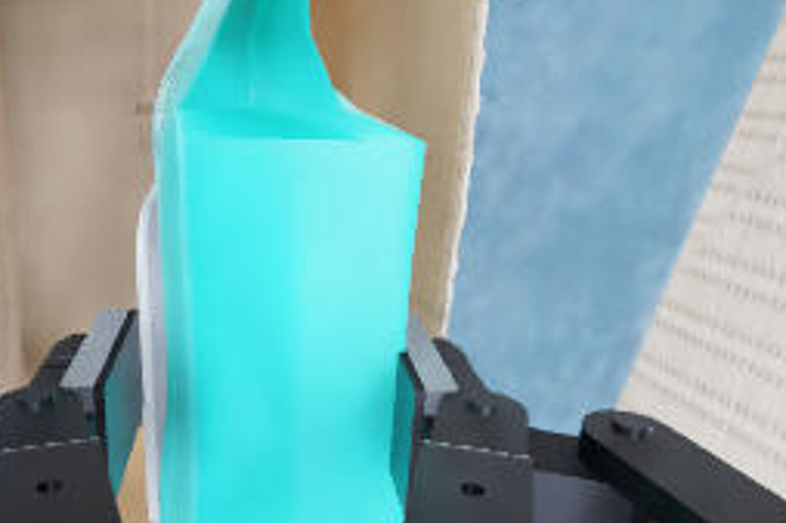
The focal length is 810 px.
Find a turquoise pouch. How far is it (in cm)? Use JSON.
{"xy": [295, 338], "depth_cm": 13.2}
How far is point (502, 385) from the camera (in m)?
0.45
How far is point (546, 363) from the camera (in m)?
0.46
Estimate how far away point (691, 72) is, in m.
0.42
